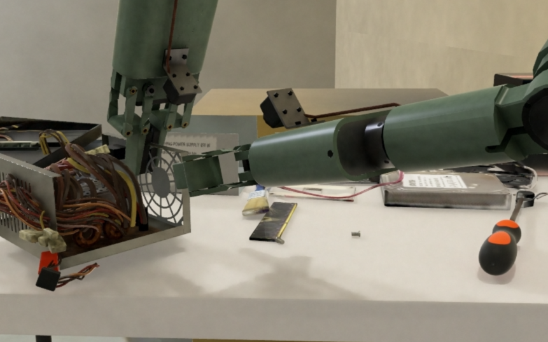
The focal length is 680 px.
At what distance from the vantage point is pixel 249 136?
3.266ft

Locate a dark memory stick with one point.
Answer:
(276, 217)

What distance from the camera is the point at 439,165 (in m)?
0.437

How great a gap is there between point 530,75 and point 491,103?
0.624 m

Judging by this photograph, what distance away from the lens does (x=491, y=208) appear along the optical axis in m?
0.799

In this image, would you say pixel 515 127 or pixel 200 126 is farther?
pixel 200 126

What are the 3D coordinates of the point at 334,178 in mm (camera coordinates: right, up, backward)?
(41, -5, -463)

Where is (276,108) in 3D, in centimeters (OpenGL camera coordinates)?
(0.2, 5.0, -53.7)

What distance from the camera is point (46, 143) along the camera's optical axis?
685mm

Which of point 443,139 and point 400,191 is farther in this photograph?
point 400,191

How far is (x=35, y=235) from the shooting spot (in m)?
0.558

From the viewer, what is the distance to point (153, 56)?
0.622m

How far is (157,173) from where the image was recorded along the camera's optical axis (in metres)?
0.692

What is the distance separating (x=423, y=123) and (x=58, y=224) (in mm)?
322

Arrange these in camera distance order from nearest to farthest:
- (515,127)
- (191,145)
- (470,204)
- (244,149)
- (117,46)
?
1. (515,127)
2. (244,149)
3. (117,46)
4. (470,204)
5. (191,145)

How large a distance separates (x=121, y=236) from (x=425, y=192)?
1.213ft

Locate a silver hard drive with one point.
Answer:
(487, 185)

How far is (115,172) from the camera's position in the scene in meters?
0.612

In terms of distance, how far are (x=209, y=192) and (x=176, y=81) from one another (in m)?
0.144
